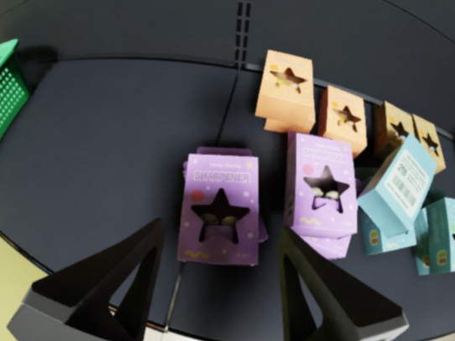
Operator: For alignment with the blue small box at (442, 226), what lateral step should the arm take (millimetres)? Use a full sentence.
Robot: Measured sideways from the fingers, the position of the blue small box at (442, 226) is 221 mm to the right.
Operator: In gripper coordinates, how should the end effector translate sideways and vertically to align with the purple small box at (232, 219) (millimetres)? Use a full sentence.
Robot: To line the gripper up with the purple small box at (232, 219) in its own frame, it should move 5 mm to the right and 14 mm down.
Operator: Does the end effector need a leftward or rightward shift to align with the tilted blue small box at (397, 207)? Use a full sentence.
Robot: In this image, the tilted blue small box at (397, 207) sits on the gripper's right.
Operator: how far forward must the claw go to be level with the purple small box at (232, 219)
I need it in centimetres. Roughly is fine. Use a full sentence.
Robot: For the fingertips to be even with the purple small box at (232, 219), the arm must advance 3 cm.
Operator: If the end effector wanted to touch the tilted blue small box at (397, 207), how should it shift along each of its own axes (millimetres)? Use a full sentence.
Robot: In the end effector's own frame, reaching the tilted blue small box at (397, 207) takes a move of 144 mm to the right, 11 mm down and 32 mm forward.
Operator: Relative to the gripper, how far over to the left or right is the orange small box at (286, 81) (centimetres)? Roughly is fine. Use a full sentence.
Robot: The lateral shift required before the jaws line up with the orange small box at (286, 81) is 7 cm to the right.
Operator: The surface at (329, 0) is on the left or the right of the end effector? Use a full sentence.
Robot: To grasp the surface at (329, 0), the jaws have to slide right.
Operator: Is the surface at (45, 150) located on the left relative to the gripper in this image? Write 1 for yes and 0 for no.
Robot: 1
